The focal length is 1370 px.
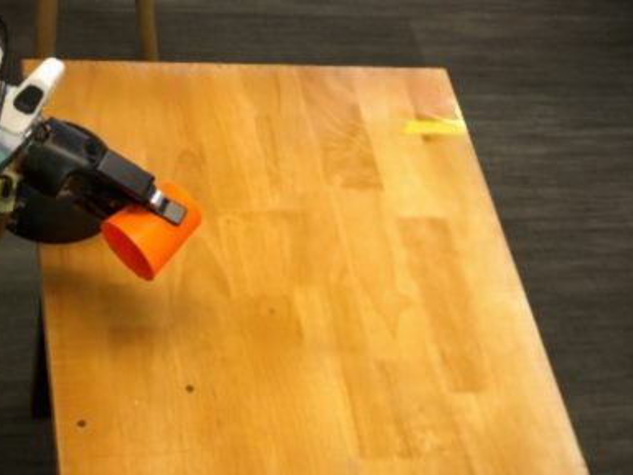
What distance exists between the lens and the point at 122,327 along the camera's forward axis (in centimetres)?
157.2

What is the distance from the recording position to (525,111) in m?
3.07

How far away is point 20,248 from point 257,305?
1010 millimetres

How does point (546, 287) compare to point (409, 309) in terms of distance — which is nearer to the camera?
point (409, 309)

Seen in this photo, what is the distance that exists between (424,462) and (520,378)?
0.600ft

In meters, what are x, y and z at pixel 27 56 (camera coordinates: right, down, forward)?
(-0.598, -0.373, 2.840)

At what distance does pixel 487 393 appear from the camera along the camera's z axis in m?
1.63

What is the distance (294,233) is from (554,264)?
1.19 m

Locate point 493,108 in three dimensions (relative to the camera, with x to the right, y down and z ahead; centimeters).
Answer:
(39.4, -28.8, 305.7)

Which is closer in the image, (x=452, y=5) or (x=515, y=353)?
(x=515, y=353)

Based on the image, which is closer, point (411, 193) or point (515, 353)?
point (515, 353)

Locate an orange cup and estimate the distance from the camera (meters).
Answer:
(135, 233), 1.382 meters

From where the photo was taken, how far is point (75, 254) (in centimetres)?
162.3

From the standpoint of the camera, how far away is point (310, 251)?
1.71m

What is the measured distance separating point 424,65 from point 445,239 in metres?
1.39

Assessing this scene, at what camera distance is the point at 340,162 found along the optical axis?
181.6 cm

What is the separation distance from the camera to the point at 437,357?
64.73 inches

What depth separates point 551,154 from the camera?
3.00 m
